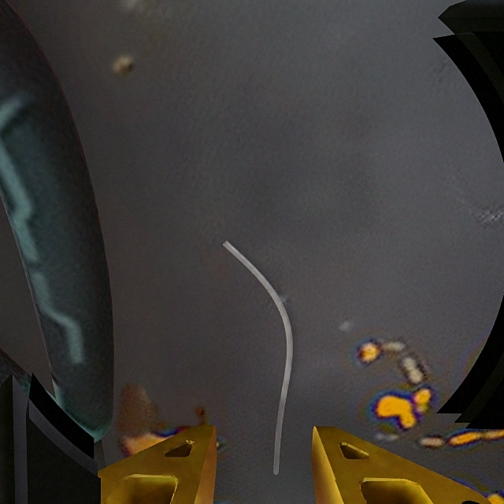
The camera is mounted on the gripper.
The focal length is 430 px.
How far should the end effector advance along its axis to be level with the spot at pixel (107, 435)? 21 millimetres or so.
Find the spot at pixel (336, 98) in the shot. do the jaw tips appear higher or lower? The jaw tips are lower in the shot.
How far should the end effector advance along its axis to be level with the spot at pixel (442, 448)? 19 millimetres or so.
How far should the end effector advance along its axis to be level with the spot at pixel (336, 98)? 26 millimetres or so.
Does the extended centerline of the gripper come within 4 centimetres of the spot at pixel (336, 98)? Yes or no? no
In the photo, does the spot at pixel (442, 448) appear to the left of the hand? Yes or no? no
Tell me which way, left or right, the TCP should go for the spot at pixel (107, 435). Left, that's it.
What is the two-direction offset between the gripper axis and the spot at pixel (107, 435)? Move 48 millimetres to the left and 23 millimetres down.
